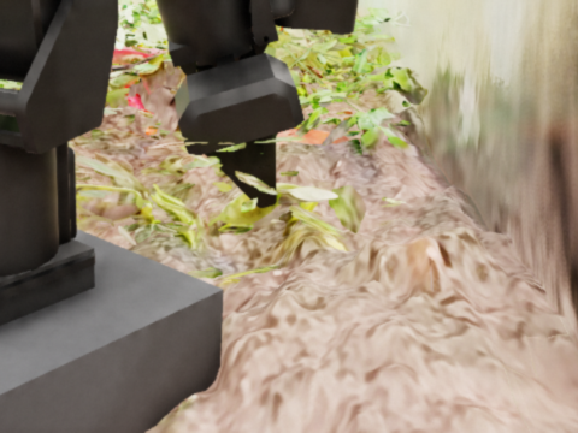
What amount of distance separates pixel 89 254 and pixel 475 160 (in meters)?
0.269

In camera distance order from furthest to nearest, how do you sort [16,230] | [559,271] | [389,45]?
[389,45]
[559,271]
[16,230]

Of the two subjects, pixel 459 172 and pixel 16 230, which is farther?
pixel 459 172

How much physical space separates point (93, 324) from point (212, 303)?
0.056m

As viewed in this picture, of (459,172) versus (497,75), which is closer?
(497,75)

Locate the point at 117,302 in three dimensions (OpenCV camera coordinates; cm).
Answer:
(-7.2, 3.6, 38.2)

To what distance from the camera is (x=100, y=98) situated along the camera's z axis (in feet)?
1.191

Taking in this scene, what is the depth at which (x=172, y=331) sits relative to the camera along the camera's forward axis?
38.0 centimetres

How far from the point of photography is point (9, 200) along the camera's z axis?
0.346 m

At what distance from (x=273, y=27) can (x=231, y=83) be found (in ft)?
0.197

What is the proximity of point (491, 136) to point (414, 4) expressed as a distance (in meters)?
0.201

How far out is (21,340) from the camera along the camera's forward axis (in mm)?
347

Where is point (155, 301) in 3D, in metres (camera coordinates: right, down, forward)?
(-0.056, 0.036, 0.385)

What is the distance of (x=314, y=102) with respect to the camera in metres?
0.700

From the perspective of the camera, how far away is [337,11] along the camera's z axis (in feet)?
1.654

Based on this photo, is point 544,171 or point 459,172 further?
point 459,172

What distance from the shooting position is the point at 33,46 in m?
0.331

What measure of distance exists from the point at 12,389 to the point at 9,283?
53 mm

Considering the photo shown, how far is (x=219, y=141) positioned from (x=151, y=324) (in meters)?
0.123

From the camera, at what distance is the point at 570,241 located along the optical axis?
1.393ft

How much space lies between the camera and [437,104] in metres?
0.638

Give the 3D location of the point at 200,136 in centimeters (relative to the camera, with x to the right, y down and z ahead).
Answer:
(-4.4, -4.0, 45.4)

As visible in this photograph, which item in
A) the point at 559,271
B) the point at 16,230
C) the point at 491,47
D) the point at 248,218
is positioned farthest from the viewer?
the point at 248,218
